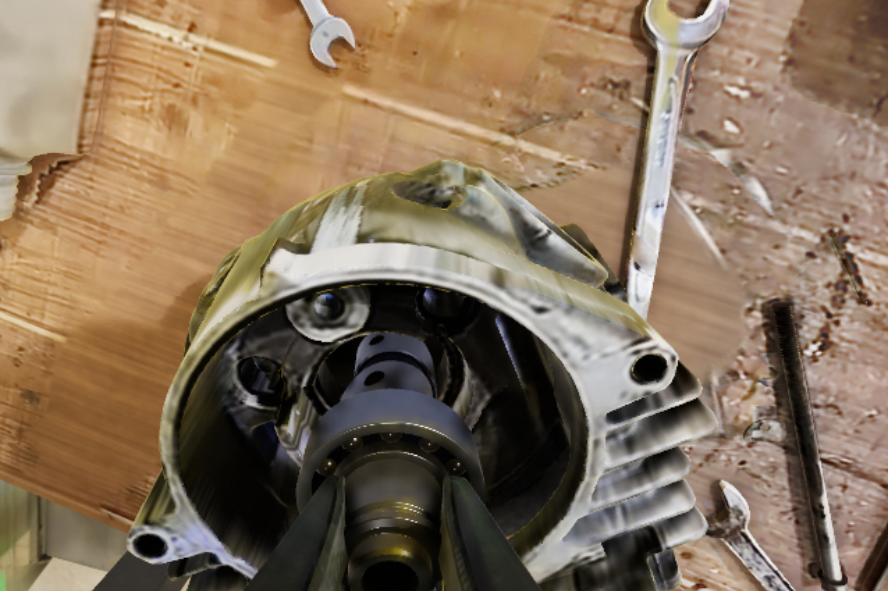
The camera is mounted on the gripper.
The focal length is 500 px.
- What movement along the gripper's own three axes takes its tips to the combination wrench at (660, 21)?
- Right by 10.3 cm, up by 9.4 cm, forward by 14.3 cm.
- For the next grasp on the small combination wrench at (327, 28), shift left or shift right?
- Left.
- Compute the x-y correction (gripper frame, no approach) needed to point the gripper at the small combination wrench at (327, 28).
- Left by 2.8 cm, up by 9.3 cm.
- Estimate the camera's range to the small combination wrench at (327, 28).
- ~21.7 cm.
